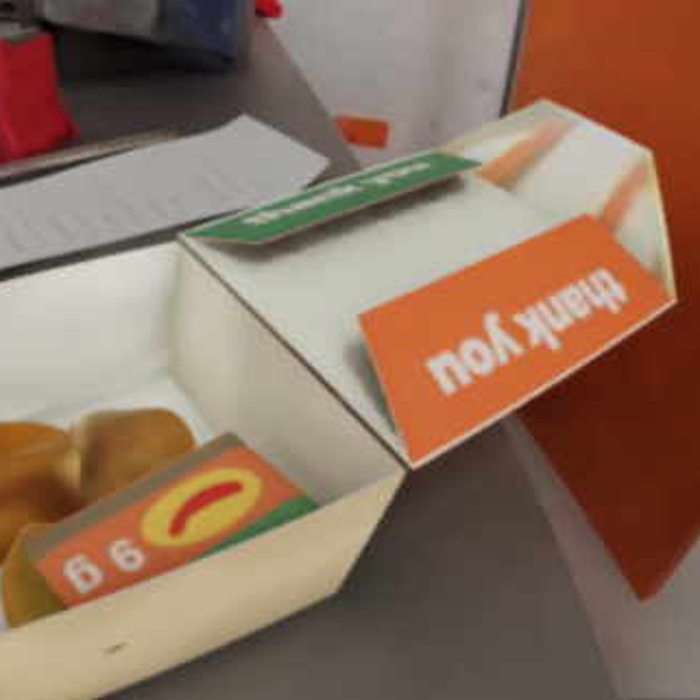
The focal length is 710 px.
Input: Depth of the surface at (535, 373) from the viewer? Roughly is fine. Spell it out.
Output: seventeen centimetres
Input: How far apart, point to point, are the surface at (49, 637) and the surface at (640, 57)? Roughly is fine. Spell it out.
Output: one hundred nineteen centimetres
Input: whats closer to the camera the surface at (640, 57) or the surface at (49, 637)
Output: the surface at (49, 637)
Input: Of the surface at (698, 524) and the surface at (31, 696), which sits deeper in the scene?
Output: the surface at (698, 524)
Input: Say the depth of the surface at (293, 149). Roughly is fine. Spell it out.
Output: thirty-nine centimetres
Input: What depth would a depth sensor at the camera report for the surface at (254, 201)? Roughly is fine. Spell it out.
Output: thirty-six centimetres
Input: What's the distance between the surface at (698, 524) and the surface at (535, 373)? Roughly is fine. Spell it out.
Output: one hundred four centimetres
